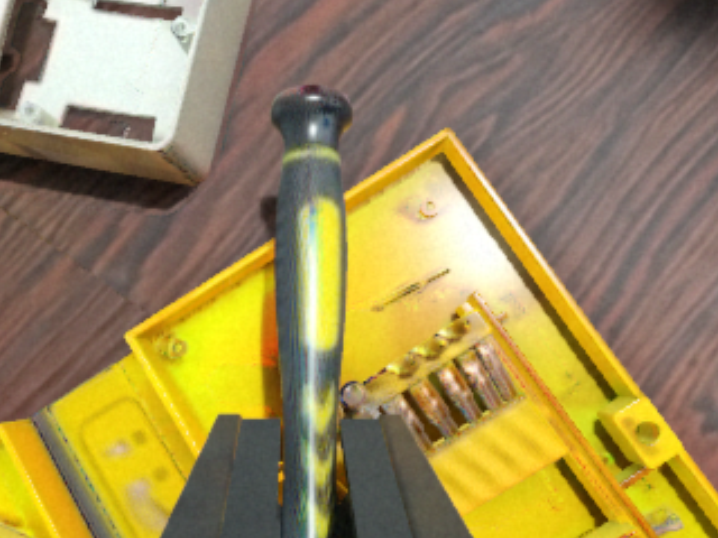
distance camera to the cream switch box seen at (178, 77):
204 millimetres
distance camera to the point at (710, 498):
172 millimetres
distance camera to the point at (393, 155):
201 millimetres
